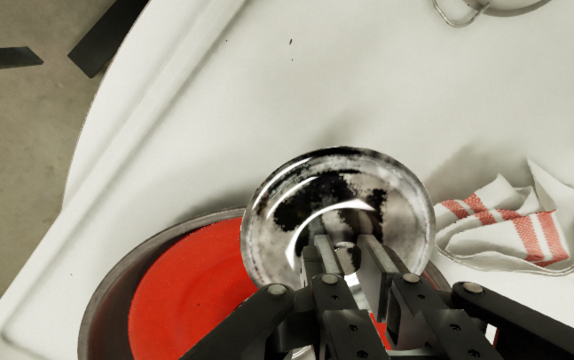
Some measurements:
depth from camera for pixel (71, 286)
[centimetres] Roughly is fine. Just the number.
31
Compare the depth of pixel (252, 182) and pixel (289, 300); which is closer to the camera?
pixel (289, 300)
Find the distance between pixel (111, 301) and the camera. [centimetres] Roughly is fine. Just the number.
27
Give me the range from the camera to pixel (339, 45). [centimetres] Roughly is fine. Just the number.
25
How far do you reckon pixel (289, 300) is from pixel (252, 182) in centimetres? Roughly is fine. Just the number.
18
